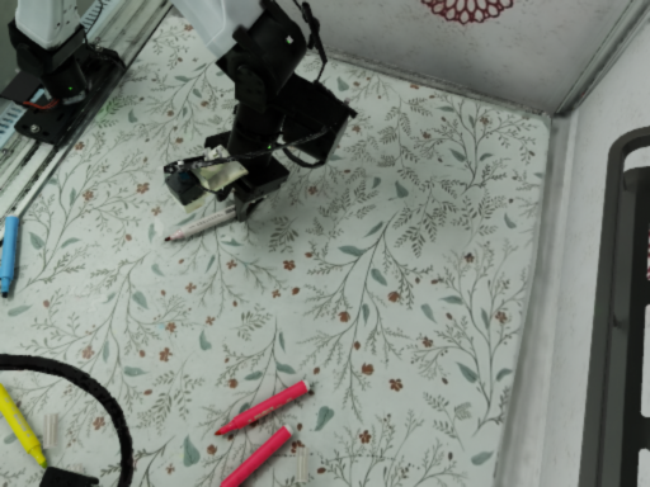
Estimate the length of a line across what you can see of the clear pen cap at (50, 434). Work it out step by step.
Real size ≈ 3.7 cm
Opposite edges: (50, 413), (50, 447)
Size in pixels = 447 - 413 = 34 px
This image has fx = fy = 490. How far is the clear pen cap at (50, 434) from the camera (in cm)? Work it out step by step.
Distance = focal length · real size / size in pixels = 490 · 3.7 / 34 = 53.3 cm
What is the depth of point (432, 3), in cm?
79.5
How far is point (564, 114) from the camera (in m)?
0.847
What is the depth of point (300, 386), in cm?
59.5
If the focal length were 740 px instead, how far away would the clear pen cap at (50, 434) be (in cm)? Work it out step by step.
Distance = focal length · real size / size in pixels = 740 · 3.7 / 34 = 80.5 cm
